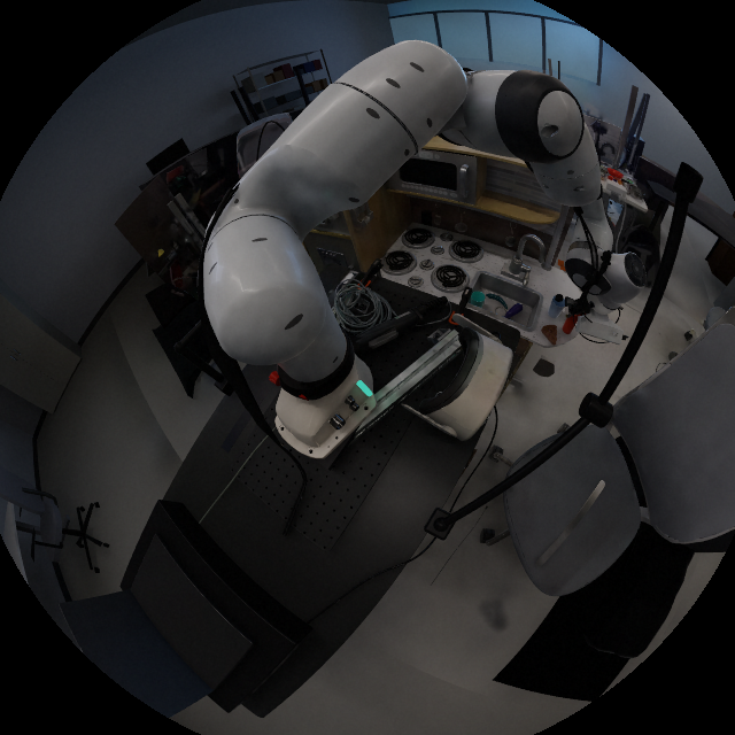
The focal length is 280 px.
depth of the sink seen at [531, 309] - 85.3 centimeters
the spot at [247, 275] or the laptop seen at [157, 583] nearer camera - The spot at [247, 275]
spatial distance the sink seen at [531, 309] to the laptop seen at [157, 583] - 135.7 centimeters
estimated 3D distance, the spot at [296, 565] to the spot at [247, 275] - 54.9 centimeters
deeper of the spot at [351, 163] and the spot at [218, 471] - The spot at [218, 471]
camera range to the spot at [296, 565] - 45.5 centimeters
